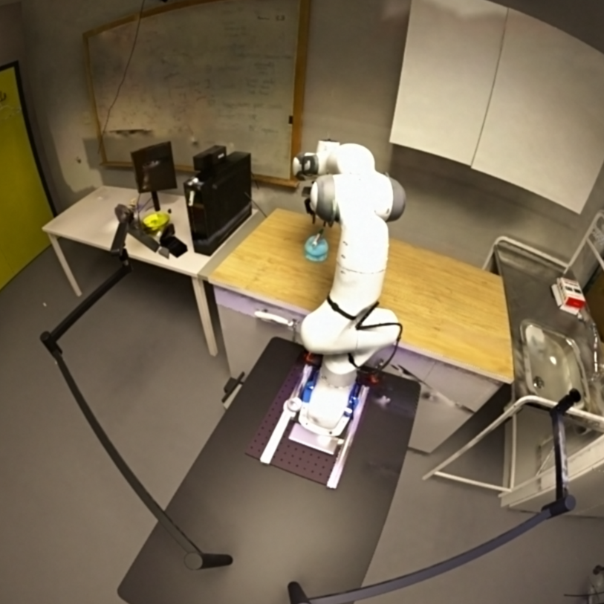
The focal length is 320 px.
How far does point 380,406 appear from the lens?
104.8 cm

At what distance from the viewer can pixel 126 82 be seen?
5.466ft

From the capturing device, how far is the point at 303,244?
142.6 cm

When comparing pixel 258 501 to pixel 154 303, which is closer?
pixel 258 501

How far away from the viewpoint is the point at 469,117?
1037 mm

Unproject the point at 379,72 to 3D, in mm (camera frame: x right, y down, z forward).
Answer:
(389, -1161, 1276)

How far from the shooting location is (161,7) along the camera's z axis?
1.220 m

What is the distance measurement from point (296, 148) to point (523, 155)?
122.2cm

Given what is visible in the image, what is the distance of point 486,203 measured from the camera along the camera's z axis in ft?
4.985

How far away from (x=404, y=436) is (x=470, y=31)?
1.550 meters

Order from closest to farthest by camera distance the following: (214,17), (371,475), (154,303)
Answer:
(371,475)
(214,17)
(154,303)

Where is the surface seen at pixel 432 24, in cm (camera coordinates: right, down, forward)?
(50.7, -108.9, 82.9)

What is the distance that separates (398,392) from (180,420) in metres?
1.283

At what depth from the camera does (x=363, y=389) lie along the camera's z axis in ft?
3.443

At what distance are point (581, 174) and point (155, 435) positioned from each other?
2583 millimetres

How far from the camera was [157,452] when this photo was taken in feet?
5.008

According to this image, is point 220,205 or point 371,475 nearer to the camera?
point 371,475
